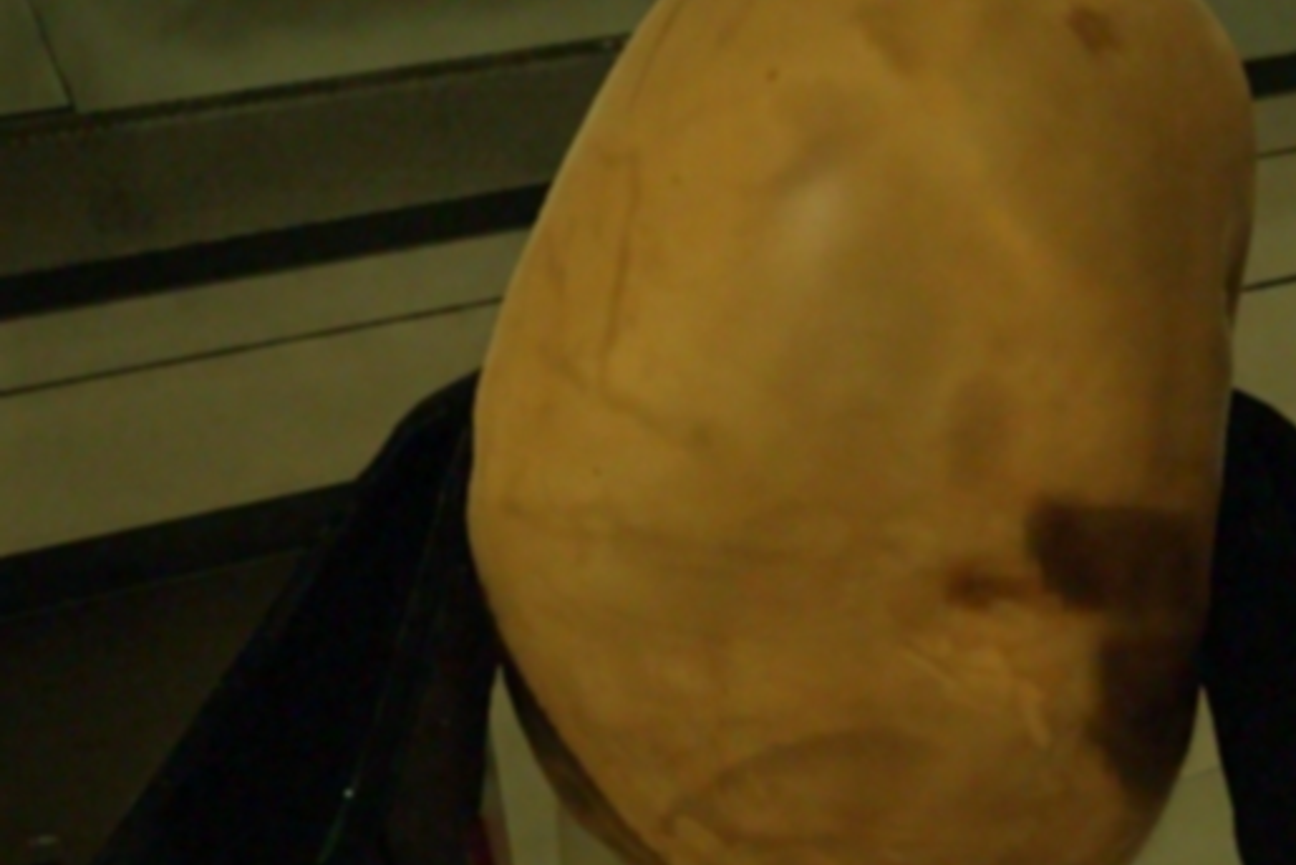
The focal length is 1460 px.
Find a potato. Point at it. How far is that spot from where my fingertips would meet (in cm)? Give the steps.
Where the fingertips would meet: pixel (845, 418), depth: about 12.4 cm
Potato: pixel (888, 172), depth: about 7.6 cm
Ahead = object depth - fingertip depth = 7.6 - 12.4 = -4.8 cm
Right of the fingertips: about 0.1 cm
Down from the fingertips: about -1.1 cm
Distance = sqrt(ahead^2 + right^2 + down^2) = sqrt((-4.8)^2 + 0.1^2 + (-1.1)^2) = 4.9 cm
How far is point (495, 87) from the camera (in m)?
0.205
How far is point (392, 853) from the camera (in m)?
0.080
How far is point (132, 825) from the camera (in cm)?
7.8
